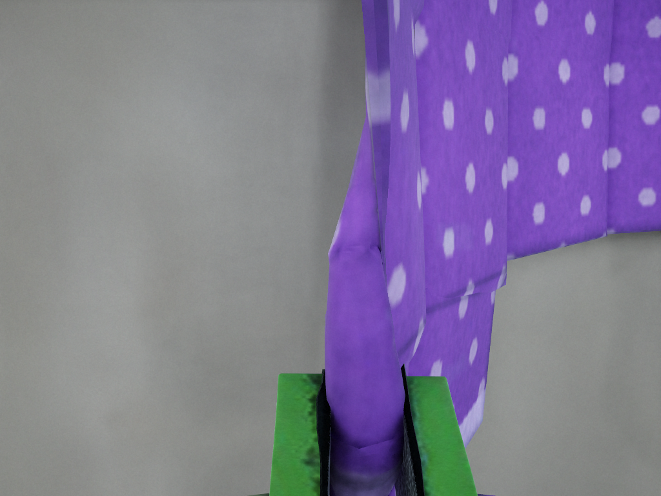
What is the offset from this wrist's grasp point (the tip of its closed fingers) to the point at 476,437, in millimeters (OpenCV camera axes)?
(67, 63, 212)

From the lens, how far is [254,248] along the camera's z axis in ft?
1.03

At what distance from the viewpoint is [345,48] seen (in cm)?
30.0

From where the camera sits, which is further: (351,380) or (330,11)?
(330,11)

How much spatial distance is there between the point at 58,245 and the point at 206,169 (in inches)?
3.12

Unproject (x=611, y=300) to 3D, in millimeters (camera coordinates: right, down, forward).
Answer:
(136, 25, 321)

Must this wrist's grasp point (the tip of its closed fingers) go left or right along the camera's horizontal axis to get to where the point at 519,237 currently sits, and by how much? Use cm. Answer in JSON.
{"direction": "right", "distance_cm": 6.5}

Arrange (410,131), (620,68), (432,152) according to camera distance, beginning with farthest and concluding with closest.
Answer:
1. (620,68)
2. (432,152)
3. (410,131)

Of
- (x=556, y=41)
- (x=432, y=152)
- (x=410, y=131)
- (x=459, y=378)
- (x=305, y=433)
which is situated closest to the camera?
(x=305, y=433)

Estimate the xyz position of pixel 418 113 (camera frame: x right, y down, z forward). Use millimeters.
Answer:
(23, -35, 171)

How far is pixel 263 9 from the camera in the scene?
0.30 meters

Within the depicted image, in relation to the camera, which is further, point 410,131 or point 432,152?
point 432,152

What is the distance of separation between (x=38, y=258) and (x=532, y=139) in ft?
0.75

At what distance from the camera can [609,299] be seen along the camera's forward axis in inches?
12.65

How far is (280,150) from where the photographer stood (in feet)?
1.01

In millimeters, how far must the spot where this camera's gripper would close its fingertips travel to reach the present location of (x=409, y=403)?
16

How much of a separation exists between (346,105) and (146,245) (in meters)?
0.11

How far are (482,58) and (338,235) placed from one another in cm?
12.0

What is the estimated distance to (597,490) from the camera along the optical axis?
33.9 cm

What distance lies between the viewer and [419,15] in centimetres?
16.9

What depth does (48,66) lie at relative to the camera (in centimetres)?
30.0

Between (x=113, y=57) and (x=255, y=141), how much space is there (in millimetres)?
73

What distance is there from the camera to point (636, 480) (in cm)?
33.8

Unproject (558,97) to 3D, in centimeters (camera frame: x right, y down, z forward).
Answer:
(8.8, -5.8, 25.7)

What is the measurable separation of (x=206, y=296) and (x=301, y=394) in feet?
0.71

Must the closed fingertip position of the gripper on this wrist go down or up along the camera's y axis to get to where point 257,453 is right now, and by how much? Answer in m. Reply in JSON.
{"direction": "down", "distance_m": 0.071}

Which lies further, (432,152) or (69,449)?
(69,449)
